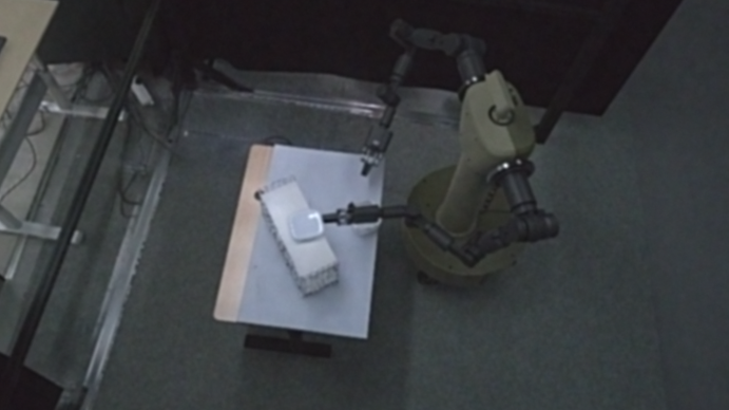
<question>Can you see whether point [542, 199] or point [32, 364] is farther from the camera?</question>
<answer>Point [542, 199]</answer>
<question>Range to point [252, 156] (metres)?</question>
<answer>Around 2.79 m</answer>
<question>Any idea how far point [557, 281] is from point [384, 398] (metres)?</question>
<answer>Around 1.06 m</answer>
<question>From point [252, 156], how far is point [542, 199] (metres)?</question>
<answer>Around 1.63 m</answer>
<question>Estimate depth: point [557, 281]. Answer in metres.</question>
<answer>Around 3.28 m</answer>
